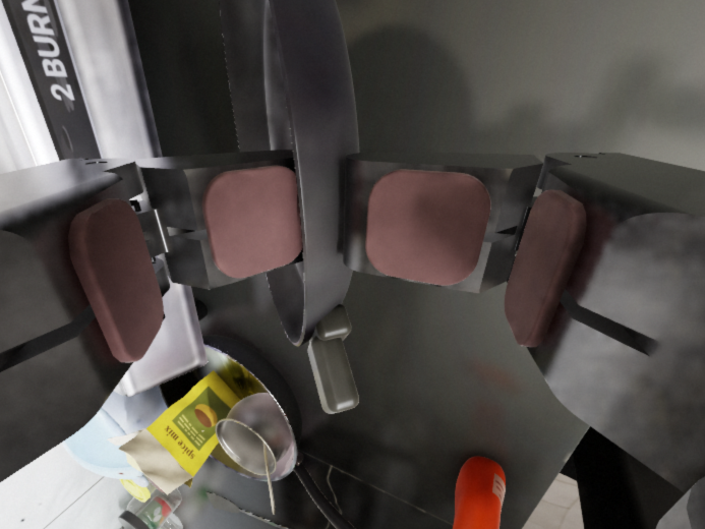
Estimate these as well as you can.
Input: For this image, determine the depth of the yellow open carton seen at x=149, y=457.
Output: 35.3cm
Input: pixel x=220, y=239 vs pixel x=100, y=481, which is further away
Output: pixel x=100, y=481
Input: Please determine how far apart the yellow open carton seen at x=149, y=457 and pixel x=614, y=203 are.
Output: 48.0cm
Input: What's the depth of pixel x=614, y=203 in this frame?
Output: 5.6cm
Input: Range to pixel x=565, y=511?
Output: 128.2cm
Input: distance camera pixel x=414, y=336
Output: 33.1cm
Input: Is pixel x=525, y=411 further away from the camera than pixel x=386, y=228? Yes or no?
Output: yes
